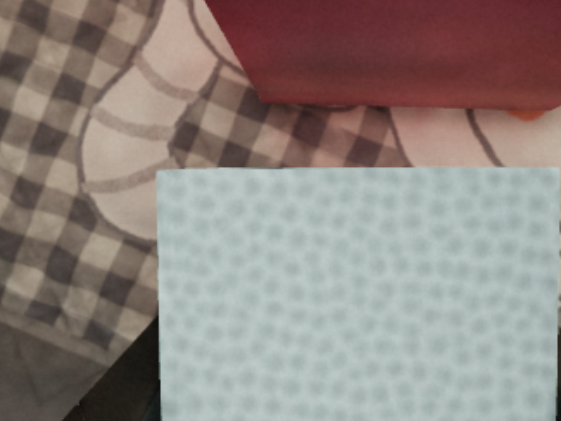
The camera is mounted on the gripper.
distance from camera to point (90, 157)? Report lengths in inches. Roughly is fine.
8 in

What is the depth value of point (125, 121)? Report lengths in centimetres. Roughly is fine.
20 cm

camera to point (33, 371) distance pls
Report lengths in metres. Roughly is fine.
0.20 m

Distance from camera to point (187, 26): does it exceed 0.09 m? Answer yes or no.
yes

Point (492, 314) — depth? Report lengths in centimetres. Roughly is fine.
8 cm

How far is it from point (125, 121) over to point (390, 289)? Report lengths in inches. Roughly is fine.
6 in

